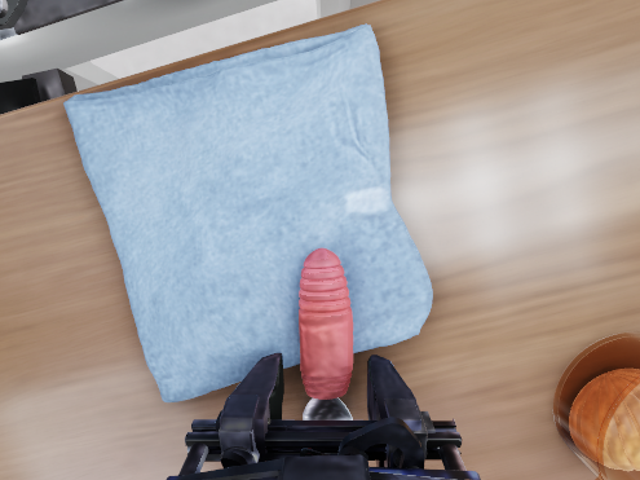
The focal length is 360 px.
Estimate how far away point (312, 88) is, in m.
0.163
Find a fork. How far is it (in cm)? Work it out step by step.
Pixel: (314, 311)
Edges: (300, 334), (352, 334)
Apparent size = 352 − 300 = 52 px
Actual size ≈ 2.4 cm
Distance = focal length × actual size ÷ apparent size = 360 × 2.4 ÷ 52 = 16.6 cm
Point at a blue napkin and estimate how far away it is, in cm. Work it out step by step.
Pixel: (173, 161)
Edges: (217, 60), (293, 365)
Apparent size = √((293 − 217)² + (365 − 60)²) = 314 px
Actual size ≈ 14.5 cm
Distance = focal length × actual size ÷ apparent size = 360 × 14.5 ÷ 314 = 16.6 cm
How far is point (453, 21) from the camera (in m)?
0.168
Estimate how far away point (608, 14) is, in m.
0.167
